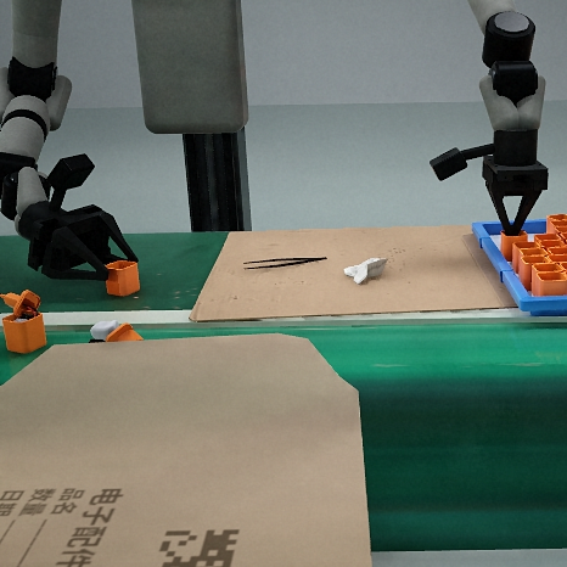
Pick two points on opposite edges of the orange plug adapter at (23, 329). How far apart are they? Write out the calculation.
Real size ≈ 6.3 cm
Edges: (19, 295), (27, 352)
Size in pixels = sqrt((27 - 19)^2 + (352 - 295)^2) = 58 px
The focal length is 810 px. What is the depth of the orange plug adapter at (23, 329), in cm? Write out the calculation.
Distance = focal length * real size / size in pixels = 810 * 6.3 / 58 = 88.0 cm
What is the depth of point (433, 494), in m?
0.594
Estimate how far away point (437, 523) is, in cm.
56.0
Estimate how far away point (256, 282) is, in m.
1.029
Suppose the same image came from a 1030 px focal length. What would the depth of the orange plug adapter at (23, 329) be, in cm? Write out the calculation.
Distance = focal length * real size / size in pixels = 1030 * 6.3 / 58 = 111.9 cm
